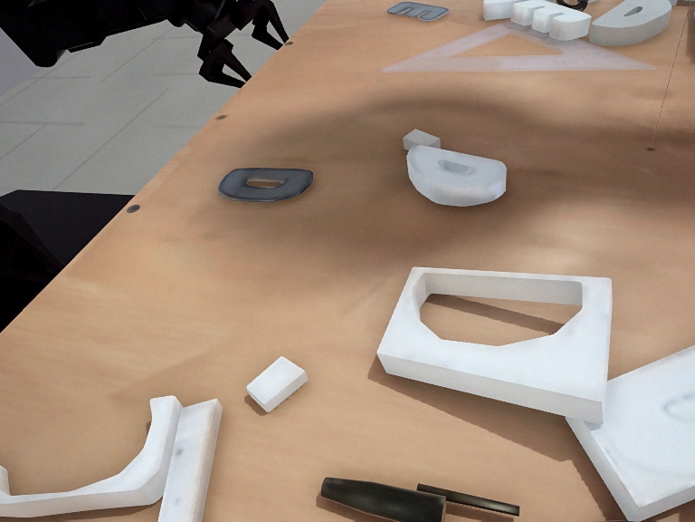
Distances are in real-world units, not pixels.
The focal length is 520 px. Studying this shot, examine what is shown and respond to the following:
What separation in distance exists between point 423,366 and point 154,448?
112 mm

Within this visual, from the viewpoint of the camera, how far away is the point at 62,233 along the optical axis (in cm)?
112.4

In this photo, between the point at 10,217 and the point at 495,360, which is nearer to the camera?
the point at 495,360

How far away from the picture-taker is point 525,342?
0.649 feet

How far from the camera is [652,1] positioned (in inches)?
16.45

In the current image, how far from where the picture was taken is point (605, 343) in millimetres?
185

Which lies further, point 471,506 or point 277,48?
point 277,48

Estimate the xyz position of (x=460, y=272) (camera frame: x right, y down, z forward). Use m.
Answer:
(0.052, 0.005, 0.238)

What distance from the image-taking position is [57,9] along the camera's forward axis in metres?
0.807

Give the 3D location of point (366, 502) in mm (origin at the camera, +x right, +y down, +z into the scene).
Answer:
(7, 85, 182)

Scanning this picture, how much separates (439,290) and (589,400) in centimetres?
9.3

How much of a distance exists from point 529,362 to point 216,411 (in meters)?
0.131

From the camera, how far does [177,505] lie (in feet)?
0.640

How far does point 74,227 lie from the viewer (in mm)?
1131

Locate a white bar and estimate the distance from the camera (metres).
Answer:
(188, 438), 0.215 metres

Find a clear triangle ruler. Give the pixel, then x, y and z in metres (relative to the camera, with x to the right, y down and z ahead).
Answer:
(432, 60), at (0.072, -0.171, 0.440)

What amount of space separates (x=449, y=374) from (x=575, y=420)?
4.8cm

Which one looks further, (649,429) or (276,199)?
(276,199)

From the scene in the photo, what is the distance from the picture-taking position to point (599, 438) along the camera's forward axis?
0.177 meters
